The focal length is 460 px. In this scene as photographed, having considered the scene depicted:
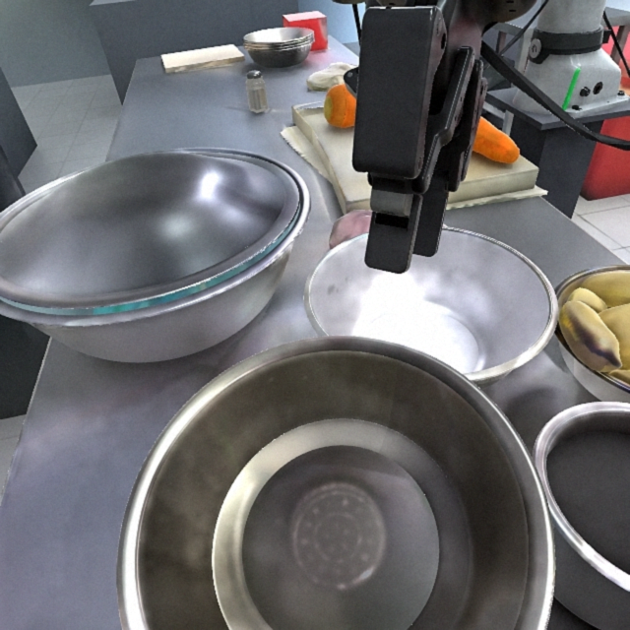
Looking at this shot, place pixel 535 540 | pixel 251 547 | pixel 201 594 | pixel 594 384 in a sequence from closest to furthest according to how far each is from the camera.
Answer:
pixel 535 540, pixel 201 594, pixel 251 547, pixel 594 384

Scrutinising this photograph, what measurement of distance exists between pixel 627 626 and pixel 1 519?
0.452 meters

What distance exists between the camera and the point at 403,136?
17.9cm

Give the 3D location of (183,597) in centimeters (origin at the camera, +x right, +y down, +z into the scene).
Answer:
(-7.7, 16.4, 27.1)

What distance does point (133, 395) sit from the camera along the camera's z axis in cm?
46.8

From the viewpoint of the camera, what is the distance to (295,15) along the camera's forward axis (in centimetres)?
152.2

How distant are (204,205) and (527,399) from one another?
1.158 ft

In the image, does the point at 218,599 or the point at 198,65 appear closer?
the point at 218,599

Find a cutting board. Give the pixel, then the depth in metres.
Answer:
[220,52], 1.532 metres

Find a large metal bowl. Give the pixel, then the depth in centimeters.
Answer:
(52,248), 41.9 centimeters

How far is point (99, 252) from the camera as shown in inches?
16.01

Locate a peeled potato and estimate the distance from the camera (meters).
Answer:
(596, 352), 0.345 meters

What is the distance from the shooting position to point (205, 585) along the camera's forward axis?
289mm

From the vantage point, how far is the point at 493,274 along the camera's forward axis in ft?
1.612

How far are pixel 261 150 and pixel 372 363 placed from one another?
0.708m

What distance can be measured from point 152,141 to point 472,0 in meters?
0.937

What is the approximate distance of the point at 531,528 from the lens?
0.774ft

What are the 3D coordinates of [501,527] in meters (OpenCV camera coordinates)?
(0.105, 0.120, 0.263)

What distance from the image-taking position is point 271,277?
1.529ft
